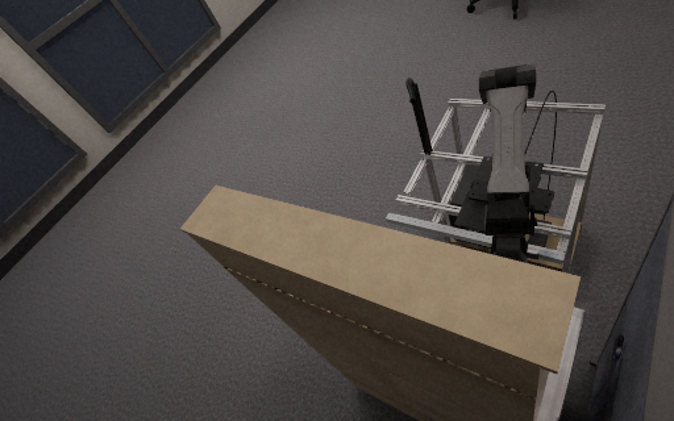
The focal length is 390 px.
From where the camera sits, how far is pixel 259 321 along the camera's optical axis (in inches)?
72.51

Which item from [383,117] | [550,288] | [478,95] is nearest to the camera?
[550,288]

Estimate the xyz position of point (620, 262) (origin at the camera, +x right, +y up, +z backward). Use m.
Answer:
(1.063, -0.195, -1.448)

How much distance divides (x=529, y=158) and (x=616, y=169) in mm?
350

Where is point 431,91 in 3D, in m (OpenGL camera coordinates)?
(0.601, 0.760, -2.466)

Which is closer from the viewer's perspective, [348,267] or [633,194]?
[348,267]

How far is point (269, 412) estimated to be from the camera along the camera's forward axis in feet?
5.114

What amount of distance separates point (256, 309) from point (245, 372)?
0.977 feet

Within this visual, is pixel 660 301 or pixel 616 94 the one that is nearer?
pixel 660 301

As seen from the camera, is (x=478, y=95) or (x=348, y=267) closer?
(x=348, y=267)

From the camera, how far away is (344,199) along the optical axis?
214.6 cm

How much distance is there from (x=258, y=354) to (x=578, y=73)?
7.282ft

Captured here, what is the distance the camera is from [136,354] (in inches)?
77.94

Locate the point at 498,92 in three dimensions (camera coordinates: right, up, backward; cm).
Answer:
(27.7, 20.3, -66.5)

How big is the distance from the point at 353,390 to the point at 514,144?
1.192 metres

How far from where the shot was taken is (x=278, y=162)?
2.563 meters

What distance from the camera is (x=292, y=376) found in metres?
1.616

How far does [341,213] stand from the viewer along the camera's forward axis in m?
2.086

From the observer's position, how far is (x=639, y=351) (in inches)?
24.35

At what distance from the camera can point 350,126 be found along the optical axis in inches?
99.54

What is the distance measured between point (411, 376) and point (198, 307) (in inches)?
60.90

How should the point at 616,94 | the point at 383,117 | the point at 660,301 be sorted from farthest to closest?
the point at 383,117 > the point at 616,94 > the point at 660,301

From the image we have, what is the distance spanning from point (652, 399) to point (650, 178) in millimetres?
1491
